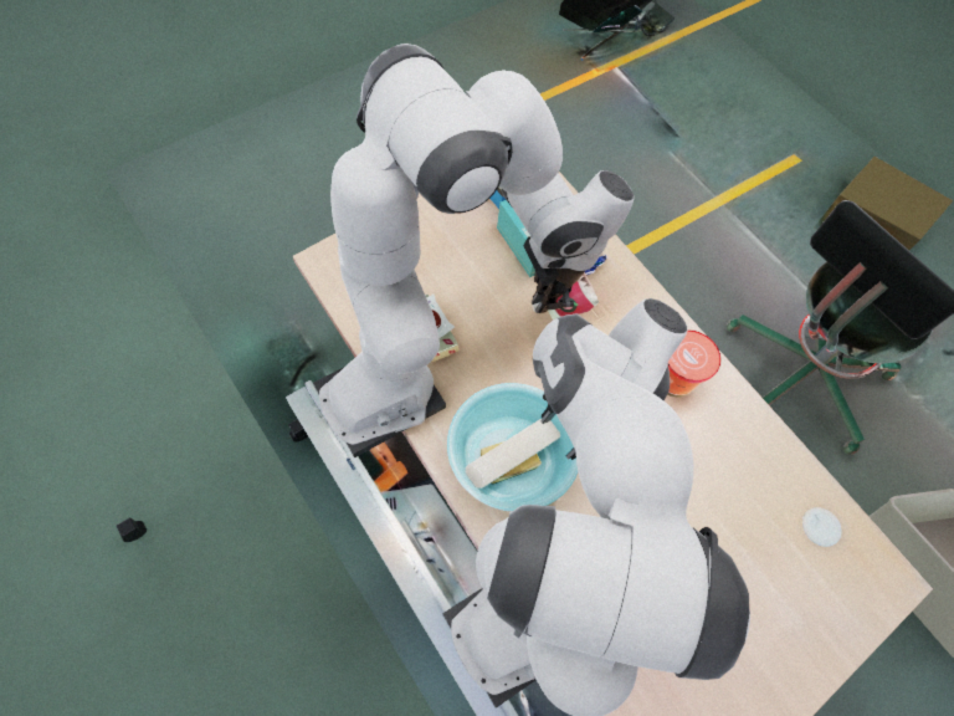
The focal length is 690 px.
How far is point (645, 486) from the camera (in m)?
0.577
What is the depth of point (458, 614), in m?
1.179
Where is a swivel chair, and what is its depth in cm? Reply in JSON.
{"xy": [890, 297], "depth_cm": 139.1}
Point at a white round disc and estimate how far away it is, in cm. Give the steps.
Location: (814, 520)
Opposite edges: (802, 527), (840, 527)
Apparent size = 840 - 802 = 38 px
Real size ≈ 7.5 cm
Distance from the camera = focal length · real size / apparent size = 690 · 7.5 / 38 = 136.2 cm
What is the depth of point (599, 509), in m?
0.603
